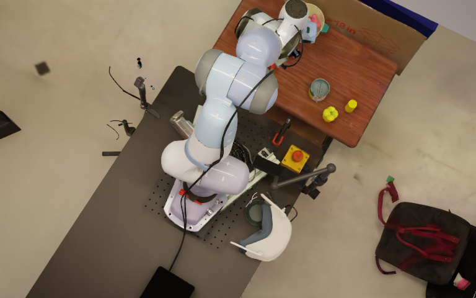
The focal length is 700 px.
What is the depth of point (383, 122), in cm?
322.2
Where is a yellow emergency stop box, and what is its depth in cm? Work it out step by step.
Location: (297, 158)
Edges: (285, 154), (309, 168)
Size in pixels = sqrt((309 - 285)^2 + (168 - 154)^2) = 28 px
Real size ≈ 9.7 cm
Depth = focal length * real size / size in pixels = 700 * 9.7 / 28 = 242.5 cm
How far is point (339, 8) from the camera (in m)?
2.419
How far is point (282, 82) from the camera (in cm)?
243.3
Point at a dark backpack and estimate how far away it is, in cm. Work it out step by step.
Location: (422, 240)
Edges: (380, 223), (458, 262)
Size in pixels = sqrt((458 - 380)^2 + (262 - 223)^2) = 87 px
Real size ≈ 38.2 cm
Depth = focal length * real size / size in pixels = 700 * 38.2 / 87 = 307.4 cm
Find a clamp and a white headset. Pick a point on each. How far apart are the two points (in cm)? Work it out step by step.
Clamp: at (279, 138), depth ≈ 241.4 cm
White headset: at (259, 213), depth ≈ 237.5 cm
Difference across the image ≈ 26.4 cm
Depth difference = 241.4 - 237.5 = 3.9 cm
Distance = sqrt(difference across the image^2 + depth difference^2) = sqrt(26.4^2 + 3.9^2) = 26.7 cm
